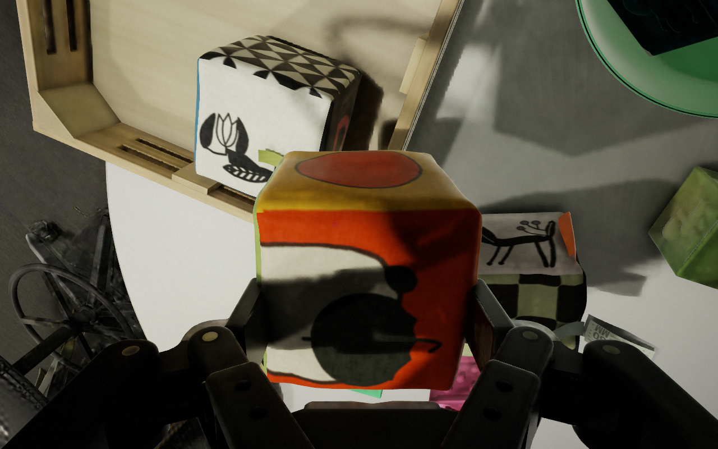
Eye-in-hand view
- In the actual world, the square plush toy at (391, 284) is how far from the surface at (131, 8) in cm?
= 31.3
- Where along the depth axis is the square plush toy at (391, 284), counting from the camera in cm?
= 14.1
- Work out whether the surface at (596, 99) or the surface at (253, 327) is the more distant one.
= surface at (596, 99)
- Which of the surface at (429, 229) and the surface at (131, 8) is at the front, depth-wise?
= surface at (429, 229)
- distance camera the surface at (376, 211)
In cm, please.
= 13.4
- Order the surface at (124, 200) and the surface at (32, 397) by distance to the camera: which is closest?
= surface at (124, 200)
